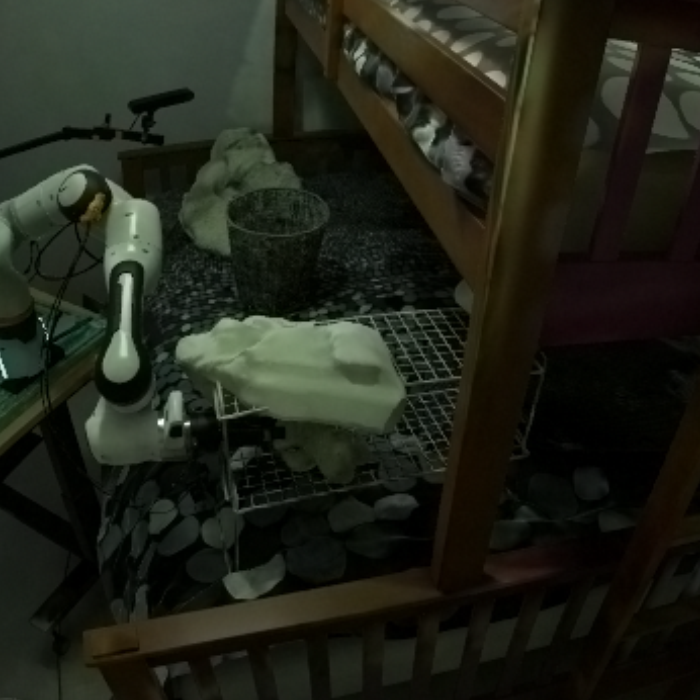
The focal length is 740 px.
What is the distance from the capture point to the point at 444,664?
1.347 metres

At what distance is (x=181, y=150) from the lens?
2.656 m

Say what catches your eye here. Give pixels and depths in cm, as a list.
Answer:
- woven wicker basket [247,280]: 195.5 cm
- pale cloth [241,357]: 114.5 cm

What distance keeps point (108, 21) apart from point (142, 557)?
6.438 feet

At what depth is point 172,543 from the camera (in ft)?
4.639

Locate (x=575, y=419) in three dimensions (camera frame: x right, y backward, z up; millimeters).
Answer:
(478, -1515, -143)

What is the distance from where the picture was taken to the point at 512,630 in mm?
1339

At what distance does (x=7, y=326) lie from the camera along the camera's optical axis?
5.269ft

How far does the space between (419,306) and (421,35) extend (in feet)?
3.475

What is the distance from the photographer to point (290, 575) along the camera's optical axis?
1.269 meters

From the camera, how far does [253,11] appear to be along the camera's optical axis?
2561 millimetres

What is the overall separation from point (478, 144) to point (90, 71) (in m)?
2.196

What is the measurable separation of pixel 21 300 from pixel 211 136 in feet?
4.651

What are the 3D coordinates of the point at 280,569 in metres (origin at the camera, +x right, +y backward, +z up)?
(-0.132, -1.286, -0.388)

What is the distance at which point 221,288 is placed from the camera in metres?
2.132
